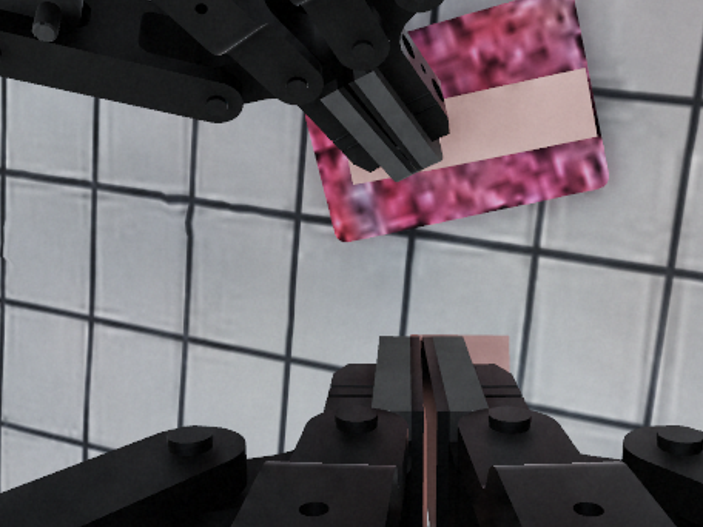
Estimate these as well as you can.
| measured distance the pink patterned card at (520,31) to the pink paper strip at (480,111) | 25 mm |
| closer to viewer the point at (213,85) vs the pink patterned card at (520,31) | The point at (213,85) |
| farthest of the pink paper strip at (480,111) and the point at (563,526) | The pink paper strip at (480,111) |
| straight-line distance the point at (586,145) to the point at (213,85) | 107 mm |
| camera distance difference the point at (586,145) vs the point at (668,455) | 147 mm |
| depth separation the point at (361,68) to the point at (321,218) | 79 mm |
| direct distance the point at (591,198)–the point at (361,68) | 87 mm |
